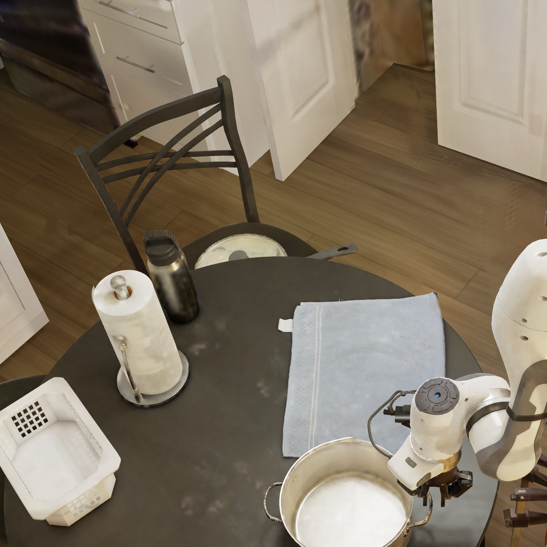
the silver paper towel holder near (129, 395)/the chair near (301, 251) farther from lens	chair
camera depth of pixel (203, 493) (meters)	2.05
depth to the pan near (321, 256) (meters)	2.68
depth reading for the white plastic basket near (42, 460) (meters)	2.16
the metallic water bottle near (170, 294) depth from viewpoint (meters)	2.26
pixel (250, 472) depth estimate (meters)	2.06
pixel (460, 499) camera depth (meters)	1.95
